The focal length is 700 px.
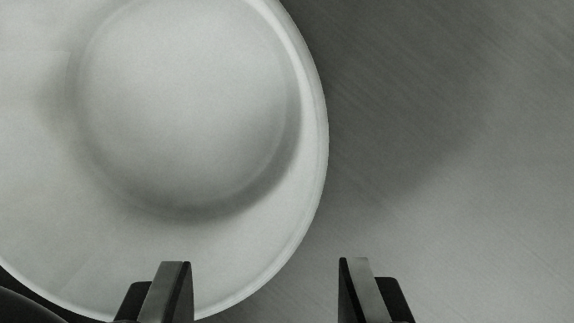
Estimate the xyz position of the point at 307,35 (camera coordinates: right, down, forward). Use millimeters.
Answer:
(8, -48, 269)

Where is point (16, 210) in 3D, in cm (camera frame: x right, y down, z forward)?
(-9.7, 1.8, 25.1)

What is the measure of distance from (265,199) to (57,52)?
0.322 feet

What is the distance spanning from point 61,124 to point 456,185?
158 mm

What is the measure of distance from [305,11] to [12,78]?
11.1cm

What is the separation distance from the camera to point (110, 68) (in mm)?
278

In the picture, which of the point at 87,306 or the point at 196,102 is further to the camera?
the point at 196,102

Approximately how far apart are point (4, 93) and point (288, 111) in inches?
4.09

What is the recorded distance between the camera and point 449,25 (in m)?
0.26

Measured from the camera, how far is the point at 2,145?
25.3cm

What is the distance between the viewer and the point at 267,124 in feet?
0.89

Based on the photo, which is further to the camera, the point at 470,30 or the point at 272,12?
the point at 470,30

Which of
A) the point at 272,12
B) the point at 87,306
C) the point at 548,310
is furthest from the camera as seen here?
the point at 548,310

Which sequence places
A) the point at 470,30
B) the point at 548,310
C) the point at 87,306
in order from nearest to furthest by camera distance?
the point at 87,306 → the point at 470,30 → the point at 548,310

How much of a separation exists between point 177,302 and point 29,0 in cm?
13.7

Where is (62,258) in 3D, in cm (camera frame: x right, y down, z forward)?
(-8.1, 3.5, 25.1)

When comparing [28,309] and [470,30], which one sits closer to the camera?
[470,30]

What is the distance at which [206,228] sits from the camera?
276 mm

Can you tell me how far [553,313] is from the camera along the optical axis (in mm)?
279

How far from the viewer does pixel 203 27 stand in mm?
267

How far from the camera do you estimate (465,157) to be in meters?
0.27

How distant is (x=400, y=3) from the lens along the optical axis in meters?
0.26

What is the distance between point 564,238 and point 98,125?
18.9 cm
